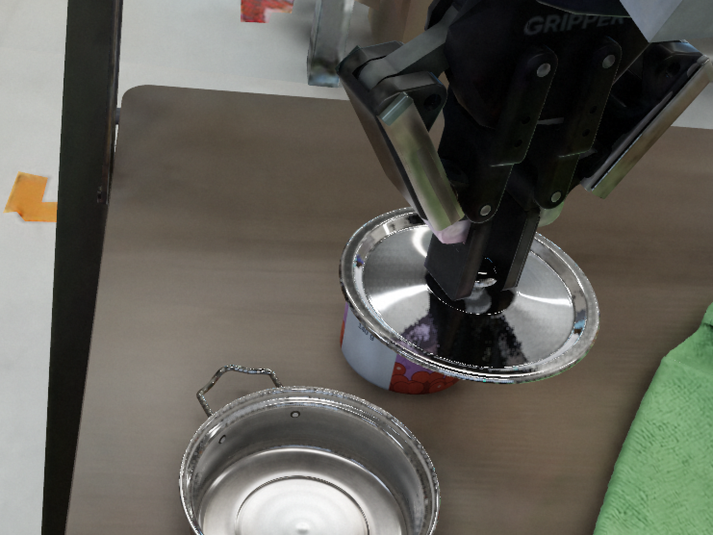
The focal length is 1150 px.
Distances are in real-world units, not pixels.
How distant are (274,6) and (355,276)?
1.900m

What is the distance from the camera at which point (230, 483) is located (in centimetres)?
46.9

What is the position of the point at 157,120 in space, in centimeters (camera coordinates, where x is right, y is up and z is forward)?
(-11.5, 8.4, 66.0)

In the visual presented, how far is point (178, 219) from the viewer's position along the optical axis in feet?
1.949

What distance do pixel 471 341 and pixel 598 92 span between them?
0.098 m

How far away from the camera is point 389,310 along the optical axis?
0.410m

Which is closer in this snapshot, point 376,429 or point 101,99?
point 376,429

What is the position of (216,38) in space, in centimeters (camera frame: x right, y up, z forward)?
(-25.8, 42.4, 211.5)

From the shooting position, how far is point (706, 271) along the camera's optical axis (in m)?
0.626

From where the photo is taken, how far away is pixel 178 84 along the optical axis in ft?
6.491

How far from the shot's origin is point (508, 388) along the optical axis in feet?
1.756

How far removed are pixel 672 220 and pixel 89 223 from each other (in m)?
0.337

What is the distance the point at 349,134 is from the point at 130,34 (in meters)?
1.498

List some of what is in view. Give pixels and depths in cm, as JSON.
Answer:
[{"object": "silver pot", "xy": [344, 473], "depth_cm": 48.1}]

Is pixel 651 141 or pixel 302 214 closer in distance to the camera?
pixel 651 141

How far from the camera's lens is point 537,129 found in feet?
1.267

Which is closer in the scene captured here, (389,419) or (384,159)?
(384,159)

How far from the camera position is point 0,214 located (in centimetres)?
165.1
